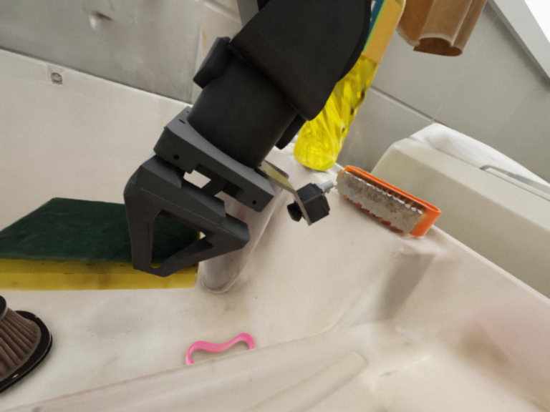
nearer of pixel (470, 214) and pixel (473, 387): pixel (473, 387)
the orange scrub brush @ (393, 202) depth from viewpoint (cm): 18
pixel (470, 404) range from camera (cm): 14
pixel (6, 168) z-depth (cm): 26
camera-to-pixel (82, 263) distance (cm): 12
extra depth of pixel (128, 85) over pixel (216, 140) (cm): 16
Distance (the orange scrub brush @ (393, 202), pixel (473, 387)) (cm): 14
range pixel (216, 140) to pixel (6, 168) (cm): 33
